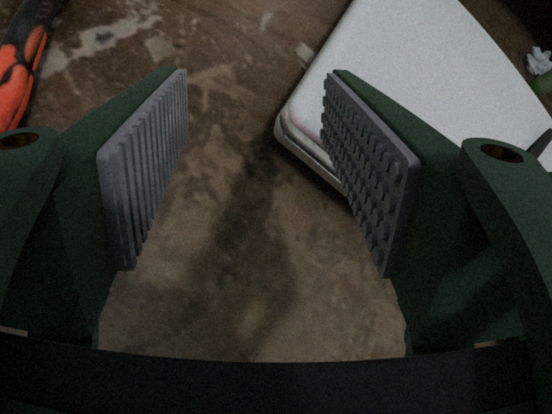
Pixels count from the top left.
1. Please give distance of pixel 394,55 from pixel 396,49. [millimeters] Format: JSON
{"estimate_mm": 5}
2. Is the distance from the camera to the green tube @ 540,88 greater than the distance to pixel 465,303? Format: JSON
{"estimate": true}
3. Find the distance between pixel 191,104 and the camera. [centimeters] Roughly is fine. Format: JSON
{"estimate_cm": 16}
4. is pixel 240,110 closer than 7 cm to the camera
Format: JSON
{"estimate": false}
